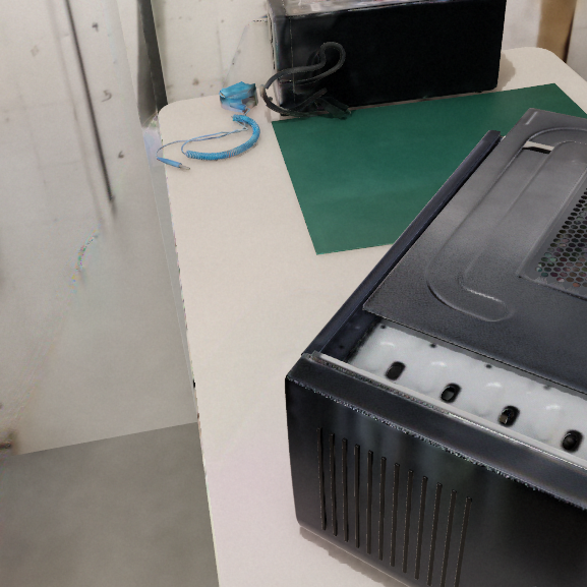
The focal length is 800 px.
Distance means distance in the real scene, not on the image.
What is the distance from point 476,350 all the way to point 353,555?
188 mm

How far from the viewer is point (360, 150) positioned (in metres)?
1.033

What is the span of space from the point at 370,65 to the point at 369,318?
618 mm

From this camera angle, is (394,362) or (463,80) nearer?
(394,362)

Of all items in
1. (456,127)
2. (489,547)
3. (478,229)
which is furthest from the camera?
(456,127)

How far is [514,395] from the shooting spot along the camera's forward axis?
49.8 cm

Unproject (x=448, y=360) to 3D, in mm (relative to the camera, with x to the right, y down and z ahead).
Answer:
(99, 43, 523)

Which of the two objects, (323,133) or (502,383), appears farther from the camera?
(323,133)

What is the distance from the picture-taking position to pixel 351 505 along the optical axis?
545 millimetres

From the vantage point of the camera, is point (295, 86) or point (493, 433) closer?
point (493, 433)

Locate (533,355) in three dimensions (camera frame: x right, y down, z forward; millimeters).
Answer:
(150, 38, 513)

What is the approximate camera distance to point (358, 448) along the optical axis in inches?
19.64

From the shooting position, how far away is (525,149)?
698 millimetres

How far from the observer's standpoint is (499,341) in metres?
0.523

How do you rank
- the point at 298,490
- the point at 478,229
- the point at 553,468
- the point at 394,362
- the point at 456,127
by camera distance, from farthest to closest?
the point at 456,127 > the point at 478,229 > the point at 298,490 > the point at 394,362 > the point at 553,468

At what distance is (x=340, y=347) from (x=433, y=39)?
2.192 feet

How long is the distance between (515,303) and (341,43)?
0.608 metres

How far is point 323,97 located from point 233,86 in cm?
14.1

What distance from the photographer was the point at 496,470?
44.6cm

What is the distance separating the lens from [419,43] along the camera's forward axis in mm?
1064

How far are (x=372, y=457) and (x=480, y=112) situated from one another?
713mm

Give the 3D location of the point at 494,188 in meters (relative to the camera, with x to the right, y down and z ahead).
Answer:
(0.162, -0.085, 0.655)

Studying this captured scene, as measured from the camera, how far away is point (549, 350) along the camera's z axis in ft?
1.691
